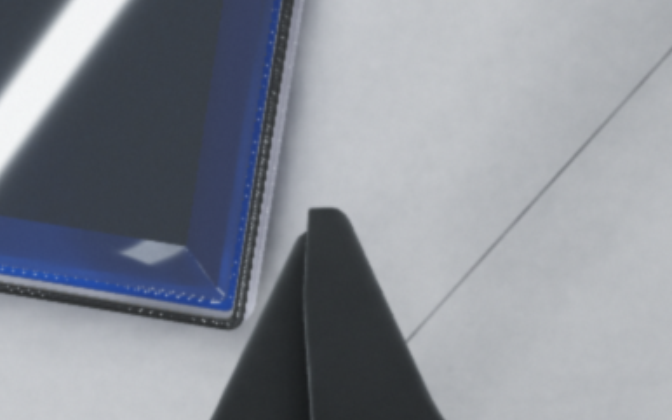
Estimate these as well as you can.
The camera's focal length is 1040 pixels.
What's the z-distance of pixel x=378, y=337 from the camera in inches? 2.8 inches
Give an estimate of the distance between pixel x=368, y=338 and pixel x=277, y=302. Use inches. 0.5 inches
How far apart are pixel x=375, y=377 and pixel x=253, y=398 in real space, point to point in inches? 0.3 inches
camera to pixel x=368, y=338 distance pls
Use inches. 2.8 inches
